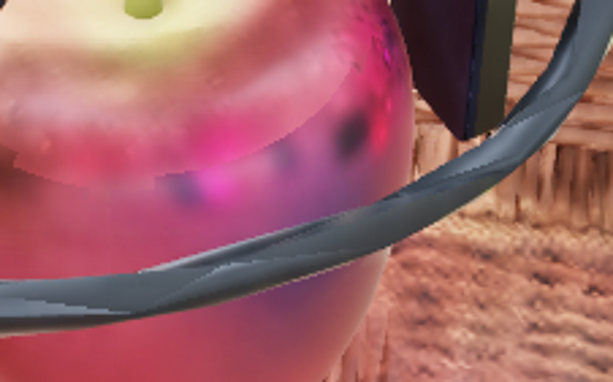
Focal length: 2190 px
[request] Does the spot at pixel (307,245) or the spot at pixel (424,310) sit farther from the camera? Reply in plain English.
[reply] The spot at pixel (424,310), by depth.
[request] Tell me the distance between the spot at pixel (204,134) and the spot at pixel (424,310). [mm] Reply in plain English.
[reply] I'd say 94 mm.
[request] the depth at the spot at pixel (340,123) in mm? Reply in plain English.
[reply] Its depth is about 282 mm.
